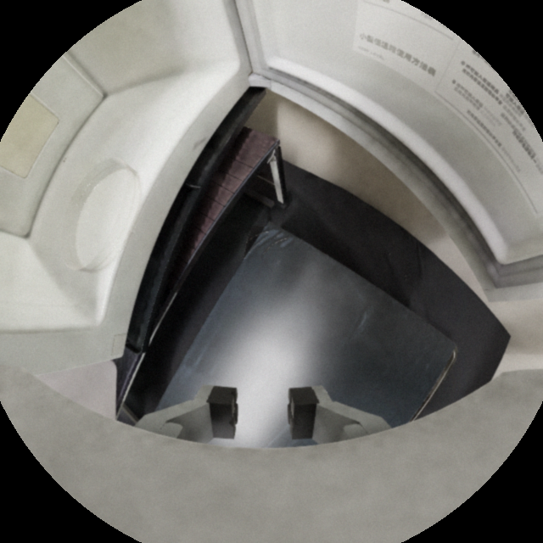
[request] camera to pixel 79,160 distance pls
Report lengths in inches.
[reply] 5.8
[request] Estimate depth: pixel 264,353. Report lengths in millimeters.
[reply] 180
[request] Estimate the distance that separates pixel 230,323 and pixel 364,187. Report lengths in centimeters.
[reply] 29.9
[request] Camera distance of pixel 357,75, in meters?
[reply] 0.086
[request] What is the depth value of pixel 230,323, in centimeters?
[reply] 18.7
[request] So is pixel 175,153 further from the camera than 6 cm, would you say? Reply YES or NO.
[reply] YES.
